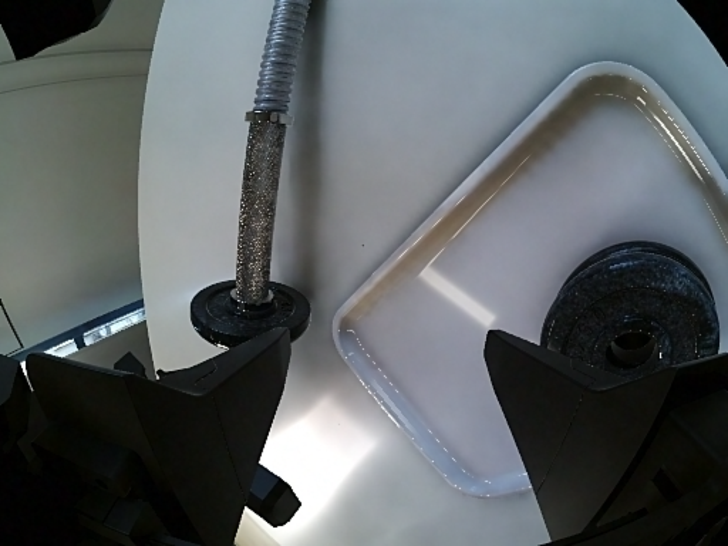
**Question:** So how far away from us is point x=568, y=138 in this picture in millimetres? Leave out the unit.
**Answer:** 129

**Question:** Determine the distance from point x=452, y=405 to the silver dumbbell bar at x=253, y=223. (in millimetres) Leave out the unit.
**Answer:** 184

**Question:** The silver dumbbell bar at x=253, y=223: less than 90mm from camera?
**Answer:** No.

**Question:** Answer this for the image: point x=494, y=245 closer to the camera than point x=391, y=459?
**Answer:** Yes.

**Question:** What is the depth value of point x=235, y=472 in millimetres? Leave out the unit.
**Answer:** 65

